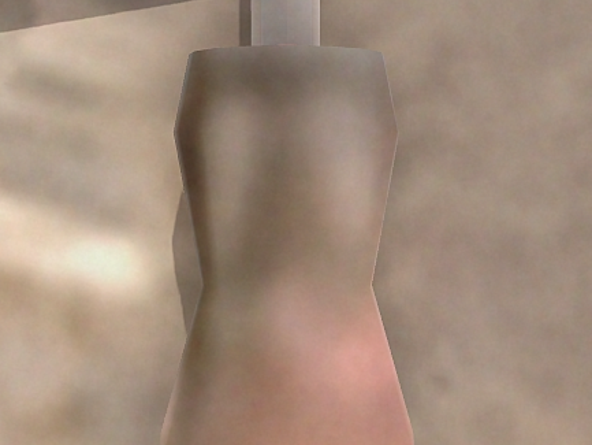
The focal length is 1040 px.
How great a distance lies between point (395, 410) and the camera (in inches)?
3.73

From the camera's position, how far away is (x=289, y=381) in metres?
0.09

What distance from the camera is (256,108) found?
88 mm

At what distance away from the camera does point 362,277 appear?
0.310 ft

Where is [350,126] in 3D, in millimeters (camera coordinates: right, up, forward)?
(5, 8, 89)

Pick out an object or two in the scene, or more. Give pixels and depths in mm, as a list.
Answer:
- brown handled screwdriver [244,438]: 89 mm

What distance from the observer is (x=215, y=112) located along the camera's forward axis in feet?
0.29

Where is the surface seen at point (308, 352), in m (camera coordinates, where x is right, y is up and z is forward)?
(0.001, -0.011, 0.090)

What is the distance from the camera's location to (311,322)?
0.09m

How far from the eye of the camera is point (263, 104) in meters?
0.09

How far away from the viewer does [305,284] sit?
9.1 cm

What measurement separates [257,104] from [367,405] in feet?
0.09
